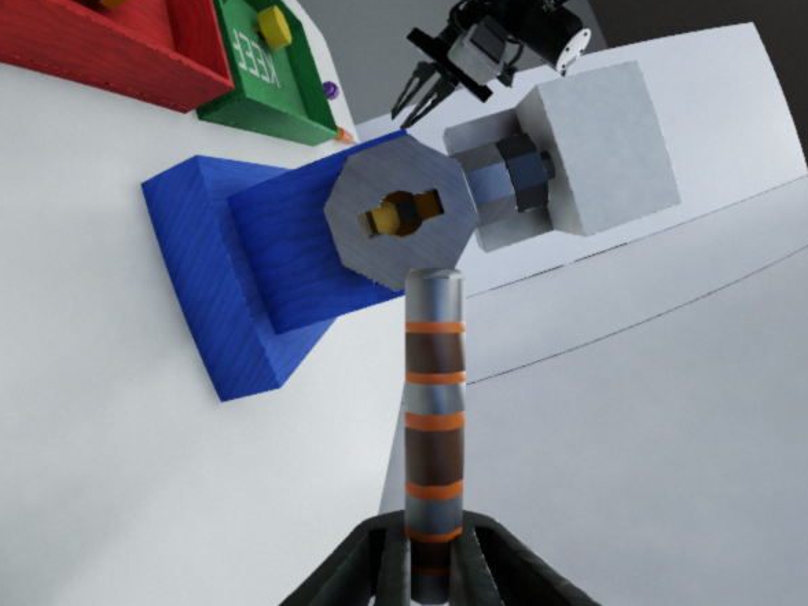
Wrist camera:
How big is the gap between the gripper tips and the long grey fixture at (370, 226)? Round it.
11 cm.
Find the gripper-frame vertical offset from the pointing axis to the plain yellow cap at (270, 19). Round it.
Up: 29 cm.
How far in the gripper's pointing direction does the plain yellow cap at (270, 19) lie beyond the fingertips? Round it.
24 cm.
How far should you strafe to line up with the plain yellow cap at (270, 19)? Round it.
Left: 13 cm.
